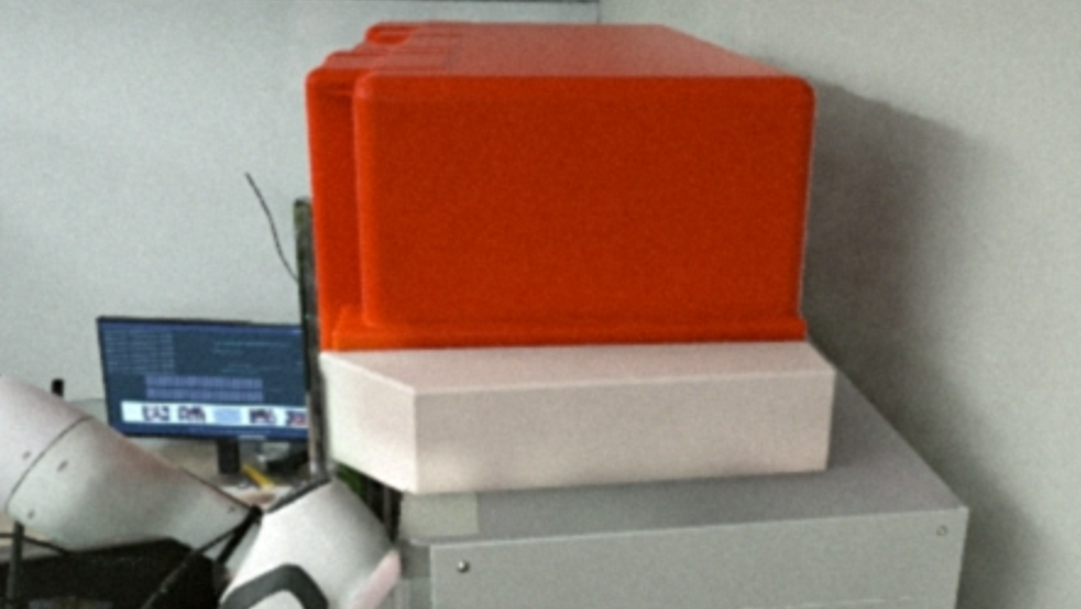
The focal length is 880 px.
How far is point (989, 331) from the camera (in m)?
0.82
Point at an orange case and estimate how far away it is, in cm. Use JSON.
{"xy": [688, 236], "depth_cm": 78.1}
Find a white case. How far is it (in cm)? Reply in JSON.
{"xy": [453, 397], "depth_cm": 70.7}
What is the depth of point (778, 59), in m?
1.31
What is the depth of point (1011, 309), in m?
0.79
